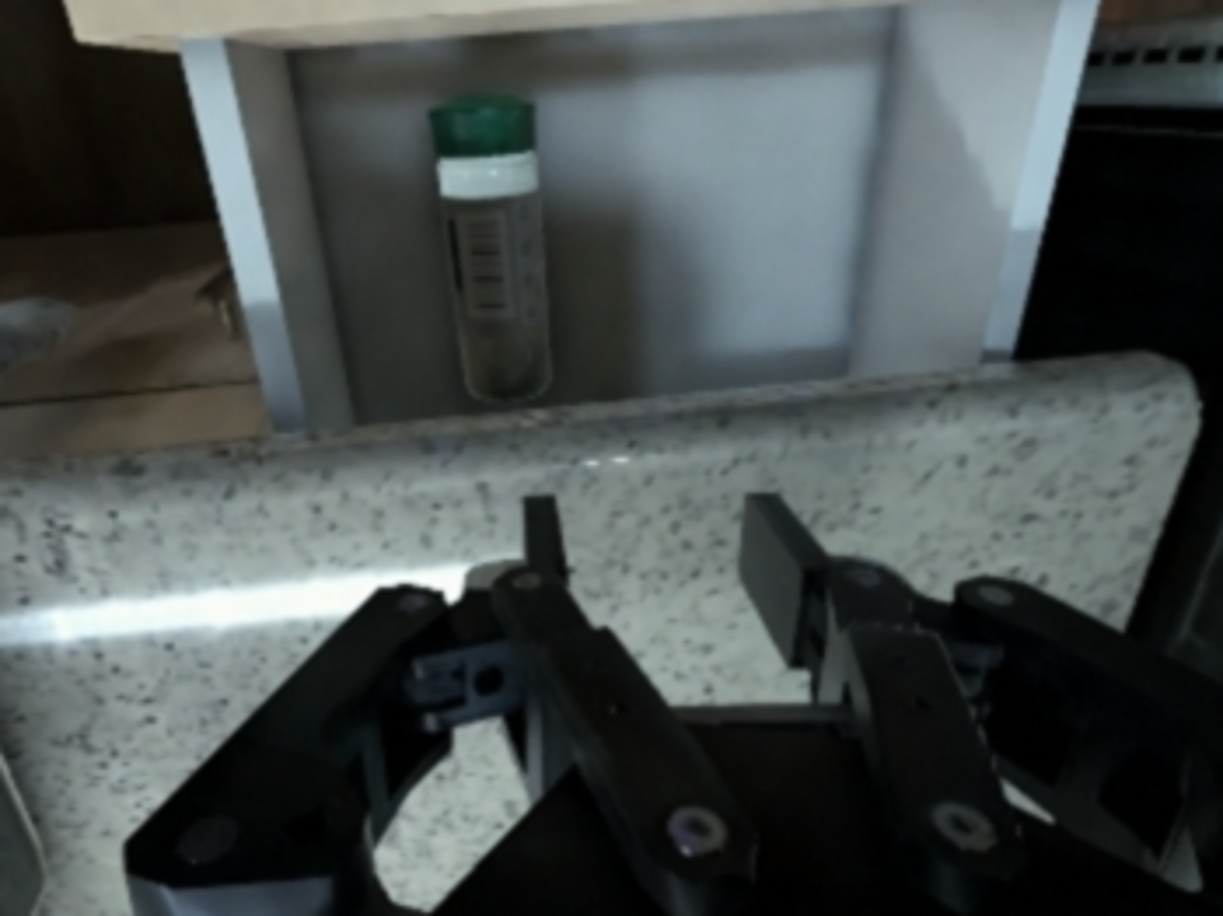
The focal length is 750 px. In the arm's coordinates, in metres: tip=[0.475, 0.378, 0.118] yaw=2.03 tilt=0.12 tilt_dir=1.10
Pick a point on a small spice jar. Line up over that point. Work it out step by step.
Small spice jar: pixel (494, 368)
Going straight down, the gripper lands at: (605, 441)
Error right in the image ≈ -0.027 m
Error up in the image ≈ -0.012 m, ignoring height (the point only appears above the landing spot because of the viewpoint)
Image right, in the arm's axes = (cos(yaw), sin(yaw)) = (cos(2.03), sin(2.03)) = (-0.443, 0.896)
Image up, in the arm's axes = (-sin(yaw), cos(yaw)) = (-0.896, -0.443)
Move = error right · image right + error up · image up = -0.027 · (-0.443, 0.896) + (-0.012) · (-0.896, -0.443) = (0.023, -0.019) m
Target = tip + move = (0.475, 0.378) + (0.023, -0.019) = (0.498, 0.359) m
Length of the move = √(0.023² + (-0.019)²) = 0.030 m
Lined up already (within 0.02 m)? 0.030 ≥ 0.02, so no
